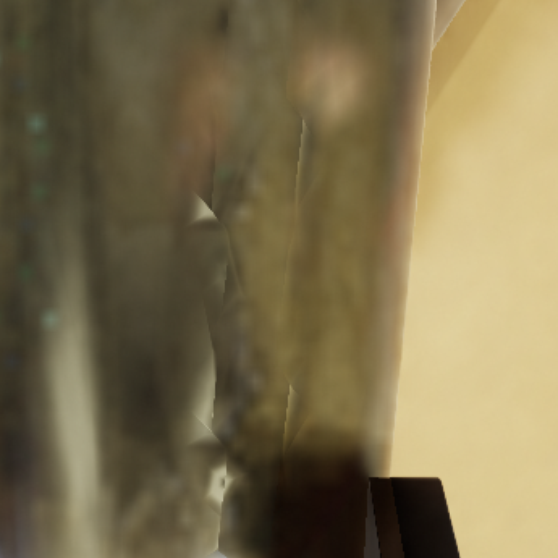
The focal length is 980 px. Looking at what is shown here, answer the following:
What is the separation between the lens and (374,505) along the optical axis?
98 mm

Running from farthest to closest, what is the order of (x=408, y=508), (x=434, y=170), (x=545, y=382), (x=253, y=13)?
(x=545, y=382) > (x=434, y=170) > (x=408, y=508) > (x=253, y=13)

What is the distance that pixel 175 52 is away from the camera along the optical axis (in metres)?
0.08

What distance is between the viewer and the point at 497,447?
0.606ft

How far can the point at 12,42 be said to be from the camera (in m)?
0.07

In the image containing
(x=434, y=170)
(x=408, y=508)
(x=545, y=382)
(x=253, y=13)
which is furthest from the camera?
(x=545, y=382)

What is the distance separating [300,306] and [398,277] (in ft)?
0.05

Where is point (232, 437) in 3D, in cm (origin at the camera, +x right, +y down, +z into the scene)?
(-0.4, 1.4, 8.9)

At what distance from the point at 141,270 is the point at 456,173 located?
0.305 ft

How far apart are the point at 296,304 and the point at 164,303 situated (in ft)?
0.04

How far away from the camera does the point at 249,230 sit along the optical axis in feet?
0.27

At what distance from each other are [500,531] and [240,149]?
0.445 feet

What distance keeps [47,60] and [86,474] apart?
1.42 inches

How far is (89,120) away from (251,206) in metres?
0.01

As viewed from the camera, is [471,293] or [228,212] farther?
[471,293]

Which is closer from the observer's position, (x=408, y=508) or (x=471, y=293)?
(x=408, y=508)

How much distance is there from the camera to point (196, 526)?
0.299ft

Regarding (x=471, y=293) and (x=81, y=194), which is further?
(x=471, y=293)

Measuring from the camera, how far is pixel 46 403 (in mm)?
84

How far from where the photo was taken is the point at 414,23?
0.09 m

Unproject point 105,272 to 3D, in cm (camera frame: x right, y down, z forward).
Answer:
(-1.4, -0.1, 8.0)

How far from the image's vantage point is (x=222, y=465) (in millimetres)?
89

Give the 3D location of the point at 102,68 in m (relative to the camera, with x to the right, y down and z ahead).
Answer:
(-0.013, -0.016, 0.074)
